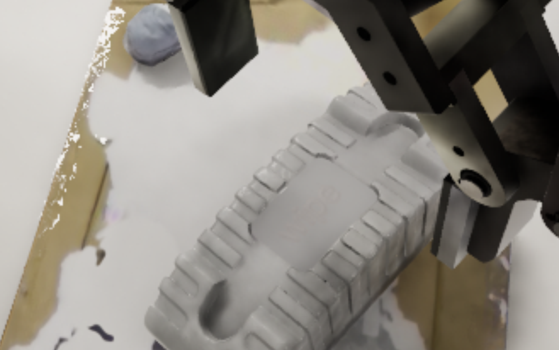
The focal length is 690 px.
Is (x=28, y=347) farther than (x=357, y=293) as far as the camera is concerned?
Yes

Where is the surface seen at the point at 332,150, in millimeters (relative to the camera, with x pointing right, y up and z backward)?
(19, 9, -262)

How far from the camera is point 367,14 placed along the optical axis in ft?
0.381

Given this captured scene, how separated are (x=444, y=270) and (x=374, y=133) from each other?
6.5cm

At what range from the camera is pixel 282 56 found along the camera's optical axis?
1.154 feet

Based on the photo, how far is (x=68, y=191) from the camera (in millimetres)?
325

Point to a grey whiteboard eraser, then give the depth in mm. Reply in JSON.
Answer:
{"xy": [298, 267], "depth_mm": 239}

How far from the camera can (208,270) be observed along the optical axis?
243 mm

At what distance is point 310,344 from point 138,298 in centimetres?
9.0

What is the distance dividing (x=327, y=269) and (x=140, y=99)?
0.159 m

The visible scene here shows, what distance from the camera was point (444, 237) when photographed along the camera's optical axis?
6.59 inches

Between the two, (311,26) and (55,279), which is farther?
(311,26)

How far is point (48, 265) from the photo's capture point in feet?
1.003

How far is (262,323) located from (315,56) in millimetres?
162

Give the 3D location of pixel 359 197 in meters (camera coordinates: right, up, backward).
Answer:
(0.027, -0.009, -0.250)

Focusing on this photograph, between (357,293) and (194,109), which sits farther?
(194,109)

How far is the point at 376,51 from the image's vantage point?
0.401 feet

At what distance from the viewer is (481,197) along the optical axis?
0.455 feet
